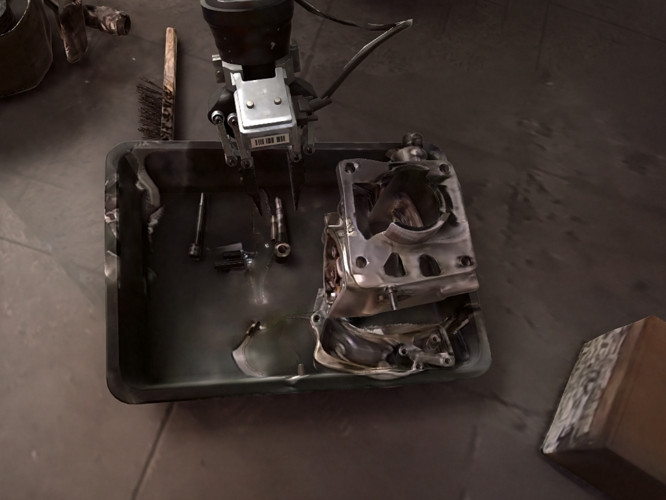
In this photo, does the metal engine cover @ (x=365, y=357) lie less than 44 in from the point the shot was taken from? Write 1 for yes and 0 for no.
1
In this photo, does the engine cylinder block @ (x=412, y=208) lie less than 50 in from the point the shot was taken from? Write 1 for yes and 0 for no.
1
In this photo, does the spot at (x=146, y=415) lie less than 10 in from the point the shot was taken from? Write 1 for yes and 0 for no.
0
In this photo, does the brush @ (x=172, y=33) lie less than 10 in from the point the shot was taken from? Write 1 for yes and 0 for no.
0
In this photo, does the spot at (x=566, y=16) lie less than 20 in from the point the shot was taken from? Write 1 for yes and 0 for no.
0
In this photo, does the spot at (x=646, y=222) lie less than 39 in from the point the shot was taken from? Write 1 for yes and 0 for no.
1
